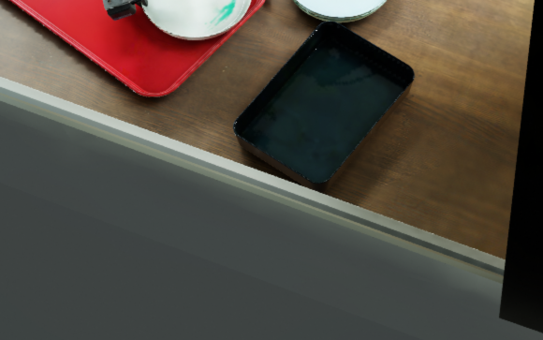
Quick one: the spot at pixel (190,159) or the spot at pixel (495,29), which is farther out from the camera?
The spot at pixel (495,29)
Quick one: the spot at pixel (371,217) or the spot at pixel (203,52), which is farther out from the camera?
The spot at pixel (203,52)
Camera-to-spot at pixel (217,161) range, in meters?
3.80 m
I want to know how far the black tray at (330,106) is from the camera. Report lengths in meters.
4.26 m
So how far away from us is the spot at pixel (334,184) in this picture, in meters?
4.20 m
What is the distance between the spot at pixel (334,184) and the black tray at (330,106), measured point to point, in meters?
0.14 m
